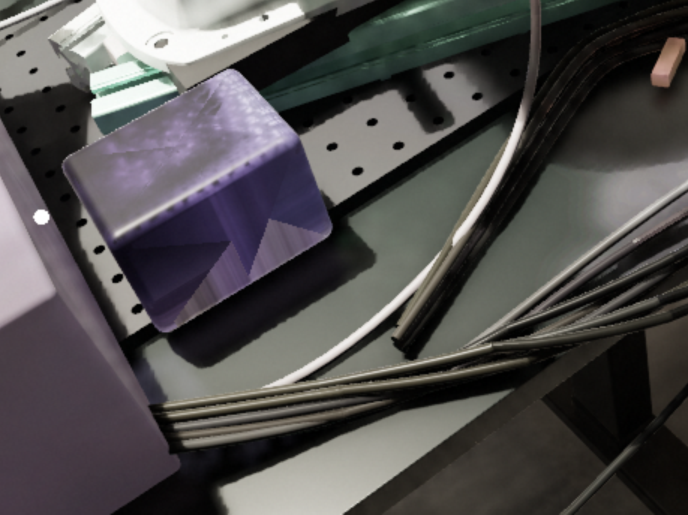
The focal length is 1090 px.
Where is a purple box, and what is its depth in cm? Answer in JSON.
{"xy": [243, 210], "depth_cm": 48.0}
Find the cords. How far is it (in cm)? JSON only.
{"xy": [403, 331], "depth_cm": 46.6}
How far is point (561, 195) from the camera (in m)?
0.520
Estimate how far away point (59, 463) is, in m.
0.405
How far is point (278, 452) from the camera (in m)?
0.453
